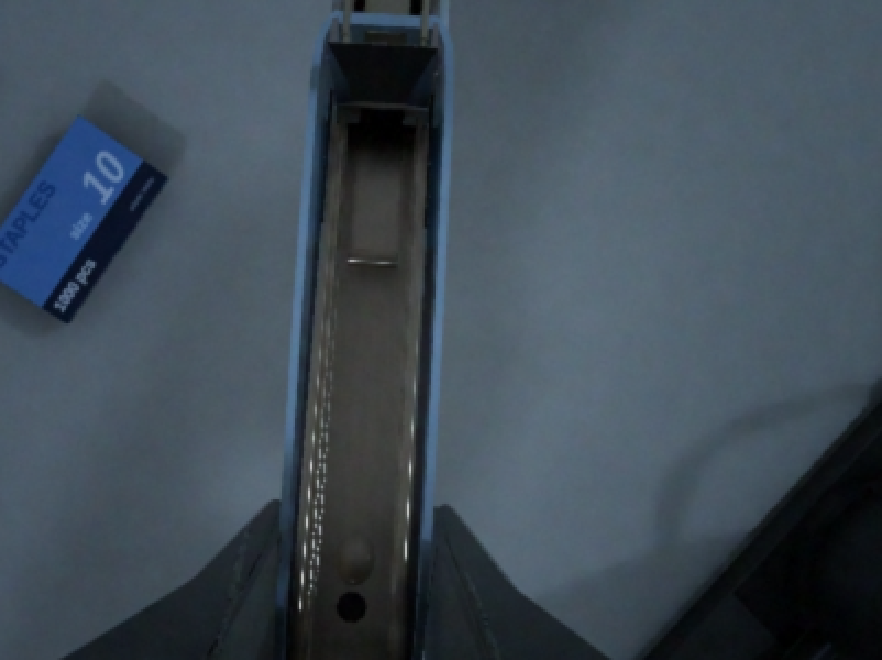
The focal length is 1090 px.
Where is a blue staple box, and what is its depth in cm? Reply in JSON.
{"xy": [40, 240], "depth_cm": 29.4}
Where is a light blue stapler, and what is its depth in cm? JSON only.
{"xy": [399, 236], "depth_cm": 14.6}
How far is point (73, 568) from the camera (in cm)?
31.9
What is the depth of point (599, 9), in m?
0.334
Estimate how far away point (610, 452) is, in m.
0.349
